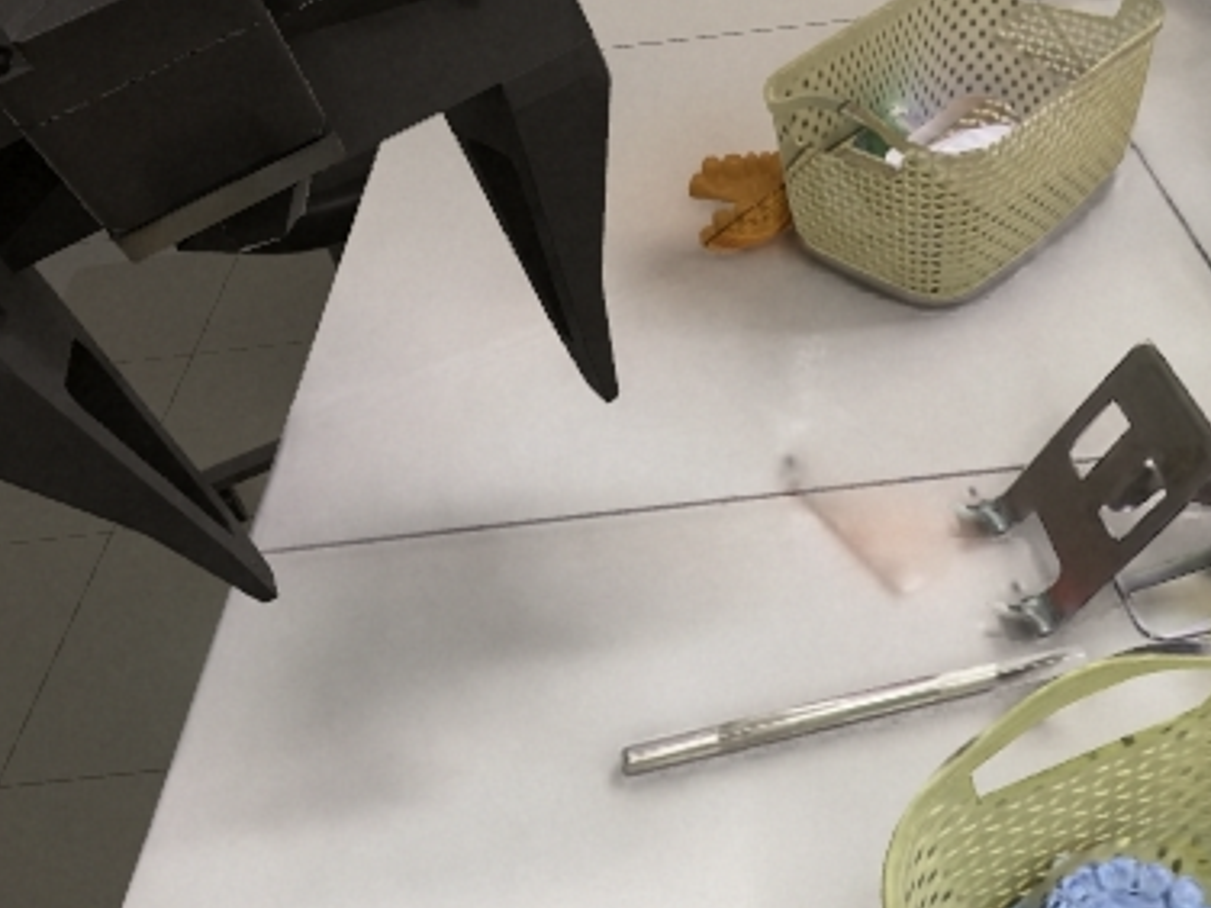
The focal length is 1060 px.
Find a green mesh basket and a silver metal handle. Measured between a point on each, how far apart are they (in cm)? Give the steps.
Green mesh basket: at (903, 78), depth ≈ 50.7 cm
Silver metal handle: at (677, 751), depth ≈ 31.3 cm
Difference in the image plane ≈ 29.8 cm
Depth difference = 50.7 - 31.3 = 19.4 cm
Straight-line distance = sqrt(difference in the image plane^2 + depth difference^2) = sqrt(29.8^2 + 19.4^2) = 35.6 cm
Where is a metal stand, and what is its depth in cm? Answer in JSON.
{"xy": [1151, 458], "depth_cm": 32.1}
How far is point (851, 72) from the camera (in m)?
0.478
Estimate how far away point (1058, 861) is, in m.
0.256
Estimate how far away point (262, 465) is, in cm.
141.8
